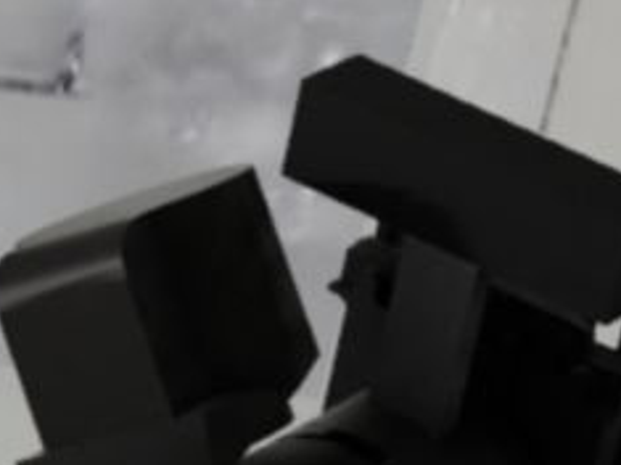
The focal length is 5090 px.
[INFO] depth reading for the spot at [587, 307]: 115 cm
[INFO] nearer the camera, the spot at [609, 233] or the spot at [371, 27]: the spot at [609, 233]
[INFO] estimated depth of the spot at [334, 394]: 124 cm
